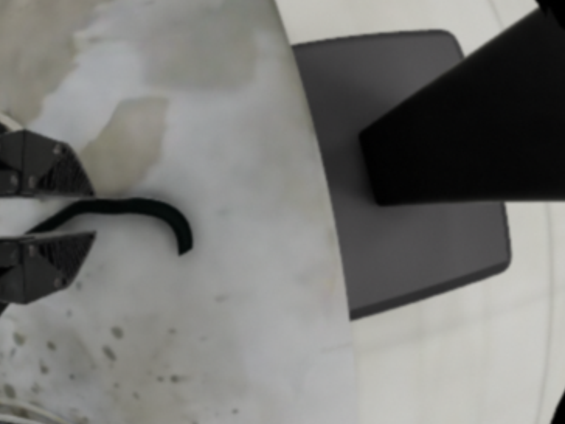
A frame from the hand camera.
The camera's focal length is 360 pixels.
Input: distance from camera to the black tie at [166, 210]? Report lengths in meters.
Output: Close to 0.193 m.
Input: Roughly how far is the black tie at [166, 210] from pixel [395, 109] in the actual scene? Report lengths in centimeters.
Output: approx 41.0 cm
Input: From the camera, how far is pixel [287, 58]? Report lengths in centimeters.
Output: 21.0 cm or so.
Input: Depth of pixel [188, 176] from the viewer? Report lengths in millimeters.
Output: About 202 mm.
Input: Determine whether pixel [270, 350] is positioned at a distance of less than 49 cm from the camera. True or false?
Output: true
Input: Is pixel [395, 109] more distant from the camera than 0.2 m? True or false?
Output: true
